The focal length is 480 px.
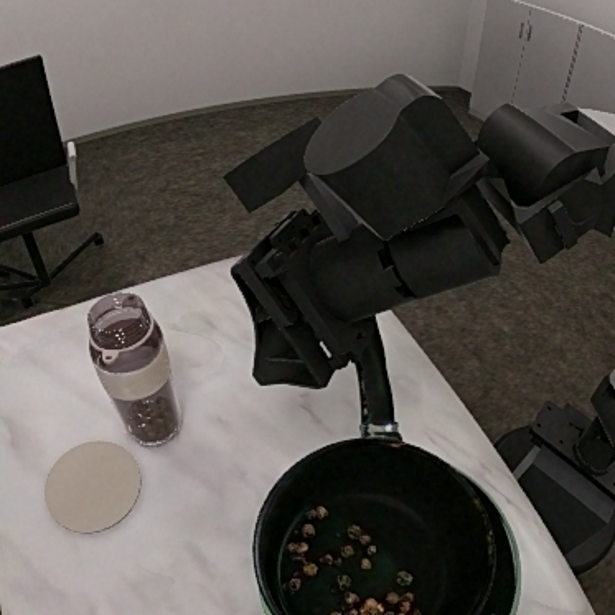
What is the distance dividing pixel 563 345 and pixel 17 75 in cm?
232.5

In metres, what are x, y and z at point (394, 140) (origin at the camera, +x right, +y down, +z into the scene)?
(0.038, -0.071, 0.193)

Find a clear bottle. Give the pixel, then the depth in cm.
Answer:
[136,355], 44.1 cm

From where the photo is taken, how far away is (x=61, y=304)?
1.780 metres

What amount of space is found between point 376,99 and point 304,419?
0.452m

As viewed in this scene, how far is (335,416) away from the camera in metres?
0.598

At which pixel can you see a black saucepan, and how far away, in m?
(381,475), 0.420 m

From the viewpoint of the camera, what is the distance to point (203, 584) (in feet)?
1.395

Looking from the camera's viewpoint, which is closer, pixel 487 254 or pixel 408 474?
pixel 487 254

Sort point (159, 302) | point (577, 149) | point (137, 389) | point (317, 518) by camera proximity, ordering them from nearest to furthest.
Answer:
point (577, 149), point (317, 518), point (137, 389), point (159, 302)

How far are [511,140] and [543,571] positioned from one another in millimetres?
476

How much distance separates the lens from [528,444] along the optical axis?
116.3cm

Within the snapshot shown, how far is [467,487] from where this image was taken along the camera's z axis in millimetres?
360

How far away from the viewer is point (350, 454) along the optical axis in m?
0.398

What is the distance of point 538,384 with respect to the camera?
63.06 inches

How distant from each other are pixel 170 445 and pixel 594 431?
544 mm

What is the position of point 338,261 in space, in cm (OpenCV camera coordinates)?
(1.9, -2.7, 28.1)

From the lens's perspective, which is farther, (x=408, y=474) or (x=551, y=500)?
(x=551, y=500)

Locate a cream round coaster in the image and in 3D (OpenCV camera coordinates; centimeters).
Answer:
(75, 482), at (-28.0, 20.6, 49.5)

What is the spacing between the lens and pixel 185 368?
64.2 centimetres
